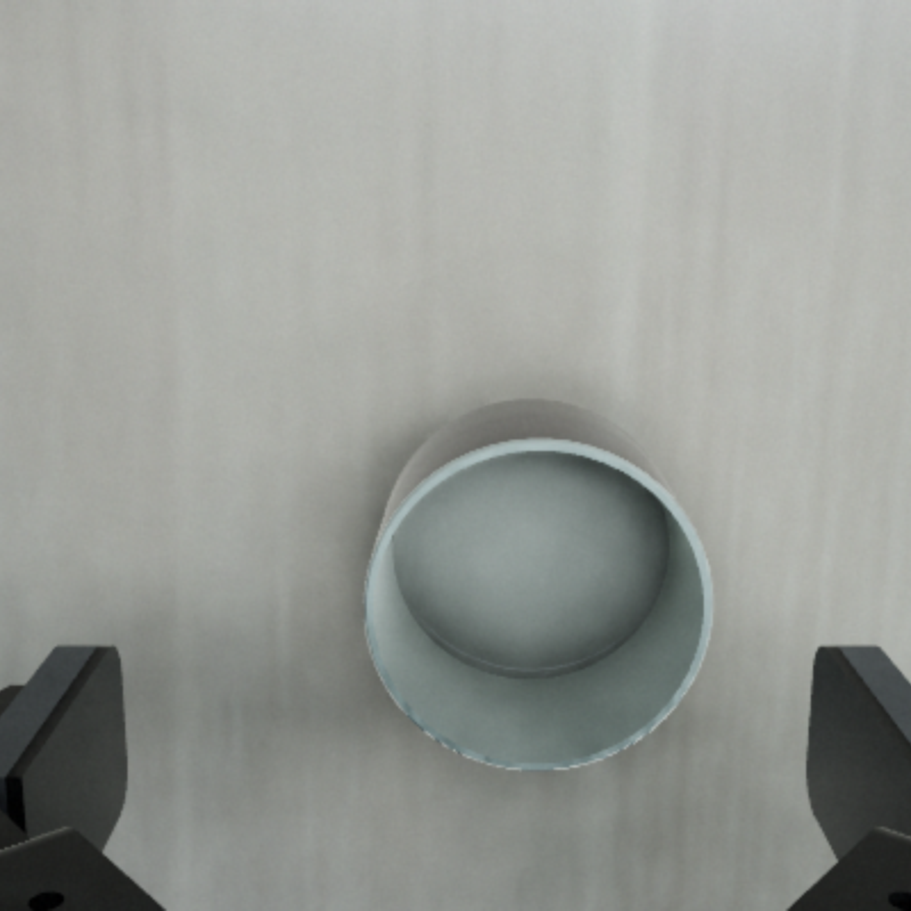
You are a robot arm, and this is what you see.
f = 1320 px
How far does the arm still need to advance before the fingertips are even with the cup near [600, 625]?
8.6 centimetres
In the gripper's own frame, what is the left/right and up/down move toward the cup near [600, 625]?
right by 2.7 centimetres / down by 2.3 centimetres
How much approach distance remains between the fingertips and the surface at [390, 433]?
9.1 centimetres
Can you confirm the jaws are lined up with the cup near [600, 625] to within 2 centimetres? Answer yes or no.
no
